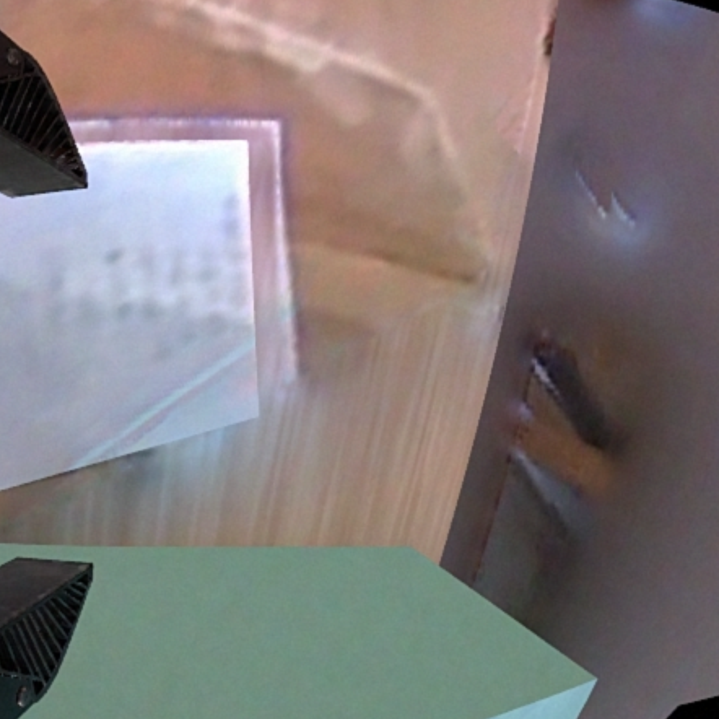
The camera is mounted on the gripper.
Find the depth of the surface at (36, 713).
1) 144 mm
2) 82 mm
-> 1
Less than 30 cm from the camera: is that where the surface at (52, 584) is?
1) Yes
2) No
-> 1
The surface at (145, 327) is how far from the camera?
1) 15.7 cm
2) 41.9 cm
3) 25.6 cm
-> 3
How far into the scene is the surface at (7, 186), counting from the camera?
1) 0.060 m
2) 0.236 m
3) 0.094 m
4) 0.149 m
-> 4
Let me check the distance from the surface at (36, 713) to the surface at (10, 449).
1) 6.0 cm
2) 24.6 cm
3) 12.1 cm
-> 3
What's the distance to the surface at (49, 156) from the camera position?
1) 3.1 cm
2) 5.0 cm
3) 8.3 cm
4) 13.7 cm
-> 4
